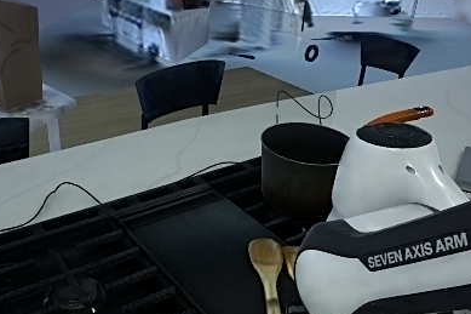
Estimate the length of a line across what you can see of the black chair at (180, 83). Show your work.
Actual size: about 15.3 cm
Edges: (176, 65), (186, 109)
Apparent size = sqrt((186 - 176)^2 + (109 - 65)^2) = 45 px
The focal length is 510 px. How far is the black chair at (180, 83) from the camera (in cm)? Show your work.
Depth = focal length * actual size / apparent size = 510 * 15.3 / 45 = 173.4 cm
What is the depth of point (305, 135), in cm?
109.8
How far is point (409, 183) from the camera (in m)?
0.451
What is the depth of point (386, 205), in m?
0.476
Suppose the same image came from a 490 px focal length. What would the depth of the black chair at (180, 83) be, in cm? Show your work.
Depth = focal length * actual size / apparent size = 490 * 15.3 / 45 = 166.6 cm
